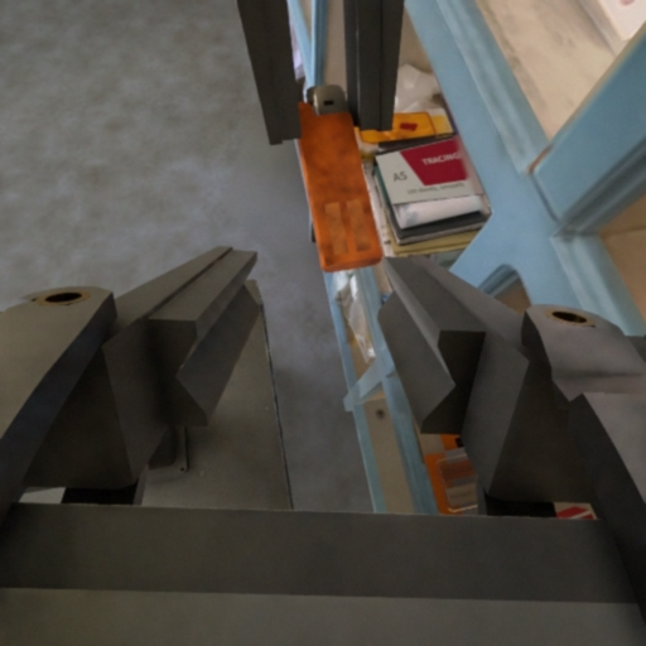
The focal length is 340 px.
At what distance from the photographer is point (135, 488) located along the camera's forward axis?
0.052 metres

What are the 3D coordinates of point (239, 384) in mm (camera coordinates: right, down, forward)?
(-167, 122, 686)

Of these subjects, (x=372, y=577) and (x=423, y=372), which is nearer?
(x=372, y=577)

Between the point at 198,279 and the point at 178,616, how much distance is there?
0.066 m

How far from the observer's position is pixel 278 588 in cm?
1.9

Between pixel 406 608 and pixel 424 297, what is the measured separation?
0.193 feet

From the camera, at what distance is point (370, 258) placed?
0.420 feet

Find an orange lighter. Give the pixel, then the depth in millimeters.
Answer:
(333, 193), 132 millimeters

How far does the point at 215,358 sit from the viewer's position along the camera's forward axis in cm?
7.3

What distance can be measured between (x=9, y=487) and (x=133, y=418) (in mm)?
31

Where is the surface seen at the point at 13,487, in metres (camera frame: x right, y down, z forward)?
(-0.020, 0.011, 0.022)

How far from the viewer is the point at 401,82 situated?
2.304ft

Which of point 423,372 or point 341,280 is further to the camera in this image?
point 341,280

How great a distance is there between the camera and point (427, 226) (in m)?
0.562

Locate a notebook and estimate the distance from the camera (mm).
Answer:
(419,232), 562 mm

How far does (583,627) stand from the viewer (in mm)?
18

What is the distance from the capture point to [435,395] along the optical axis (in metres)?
0.063

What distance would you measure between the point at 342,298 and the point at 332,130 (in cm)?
85.8

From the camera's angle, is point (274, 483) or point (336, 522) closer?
point (336, 522)
